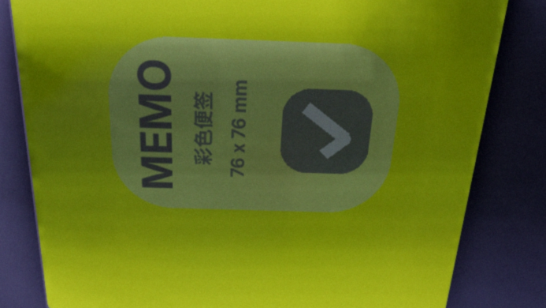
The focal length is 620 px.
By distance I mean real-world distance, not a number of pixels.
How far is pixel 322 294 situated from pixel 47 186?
54 millimetres

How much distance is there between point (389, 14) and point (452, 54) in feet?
0.041

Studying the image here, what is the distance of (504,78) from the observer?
114 mm

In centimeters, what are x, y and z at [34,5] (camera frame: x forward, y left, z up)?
(9.4, 3.7, 2.3)

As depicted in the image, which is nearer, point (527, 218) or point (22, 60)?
point (22, 60)

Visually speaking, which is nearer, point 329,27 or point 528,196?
point 329,27

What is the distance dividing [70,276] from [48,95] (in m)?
0.036

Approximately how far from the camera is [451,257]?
11.6cm

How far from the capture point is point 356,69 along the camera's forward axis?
100mm

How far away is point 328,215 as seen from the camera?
0.365 ft

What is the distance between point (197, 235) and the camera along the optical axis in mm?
112

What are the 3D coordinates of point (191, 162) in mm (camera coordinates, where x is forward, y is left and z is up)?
(106, 14, -1)

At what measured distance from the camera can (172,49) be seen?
9.8cm

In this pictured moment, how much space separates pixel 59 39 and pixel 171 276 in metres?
0.047

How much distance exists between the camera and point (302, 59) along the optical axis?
0.099 meters

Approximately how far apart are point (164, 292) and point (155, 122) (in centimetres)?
3.4

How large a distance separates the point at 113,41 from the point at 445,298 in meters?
0.078

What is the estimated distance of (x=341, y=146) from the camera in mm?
106

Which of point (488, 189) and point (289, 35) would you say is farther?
point (488, 189)

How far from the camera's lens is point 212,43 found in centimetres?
9.8

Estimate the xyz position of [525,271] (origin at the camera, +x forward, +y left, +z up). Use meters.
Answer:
(0.132, -0.054, -0.025)
